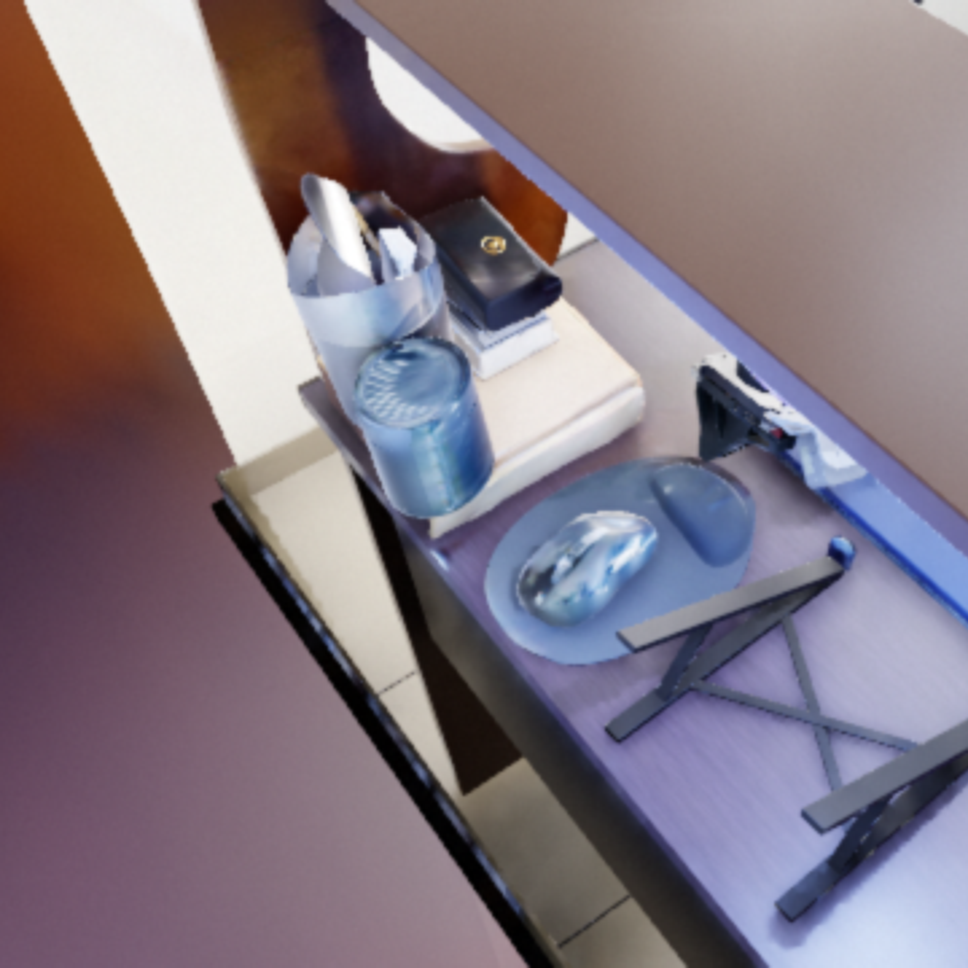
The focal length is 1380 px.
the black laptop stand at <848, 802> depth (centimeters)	87
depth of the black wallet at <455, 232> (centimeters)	118
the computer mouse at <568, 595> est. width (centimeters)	7
